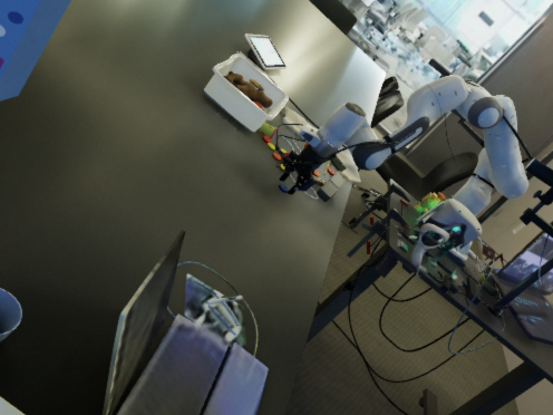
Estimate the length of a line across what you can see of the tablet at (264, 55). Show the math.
Real span ~ 18.3 cm
Edge pixels: (252, 34), (272, 68)
Span in the image = sqrt((272 - 252)**2 + (68 - 34)**2) = 39 px
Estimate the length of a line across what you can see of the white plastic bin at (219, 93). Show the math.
Real span ~ 26.3 cm
Edge pixels: (214, 67), (274, 117)
Span in the image = sqrt((274 - 214)**2 + (117 - 67)**2) = 78 px
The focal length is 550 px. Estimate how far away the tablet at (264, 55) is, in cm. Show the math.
Depth = focal length * real span / span in the image = 550 * 18.3 / 39 = 258.1 cm
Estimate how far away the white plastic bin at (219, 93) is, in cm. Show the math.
Depth = focal length * real span / span in the image = 550 * 26.3 / 78 = 185.4 cm
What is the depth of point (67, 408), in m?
0.82
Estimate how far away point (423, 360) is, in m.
3.20
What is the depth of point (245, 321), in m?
1.23
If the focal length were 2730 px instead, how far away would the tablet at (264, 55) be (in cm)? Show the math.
Depth = focal length * real span / span in the image = 2730 * 18.3 / 39 = 1281.0 cm
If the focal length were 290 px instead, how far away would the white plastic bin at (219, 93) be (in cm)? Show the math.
Depth = focal length * real span / span in the image = 290 * 26.3 / 78 = 97.8 cm
